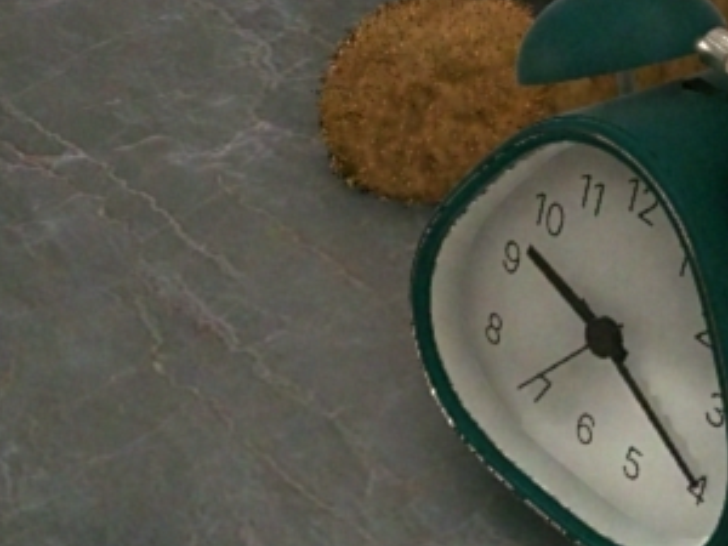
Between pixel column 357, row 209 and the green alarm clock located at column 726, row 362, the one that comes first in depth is the green alarm clock located at column 726, row 362.
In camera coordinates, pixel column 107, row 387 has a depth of 15.6 inches.
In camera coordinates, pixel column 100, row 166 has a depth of 17.9 inches.
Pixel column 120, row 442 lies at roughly 15.1 inches from the camera.
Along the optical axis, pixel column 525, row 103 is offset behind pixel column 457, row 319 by 2.6 inches.
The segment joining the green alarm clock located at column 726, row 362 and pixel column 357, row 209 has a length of 5.9 inches.
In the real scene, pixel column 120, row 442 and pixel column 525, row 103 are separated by 4.8 inches, point to point.
